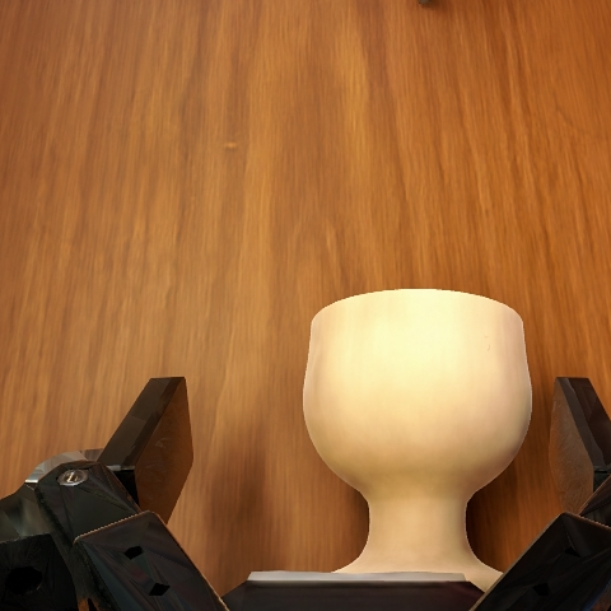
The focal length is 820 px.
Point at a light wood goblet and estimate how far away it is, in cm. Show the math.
Position in the image: (378, 423)
Edges: (305, 421), (520, 447)
Span in pixels = √((520 − 305)² + (447 − 421)²) = 217 px
Actual span ≈ 4.3 cm
Distance = focal length × actual span / span in pixels = 820 × 4.3 / 217 = 16.2 cm
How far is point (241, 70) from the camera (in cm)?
24.8
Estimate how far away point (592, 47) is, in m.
0.247
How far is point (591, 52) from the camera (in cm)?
24.6
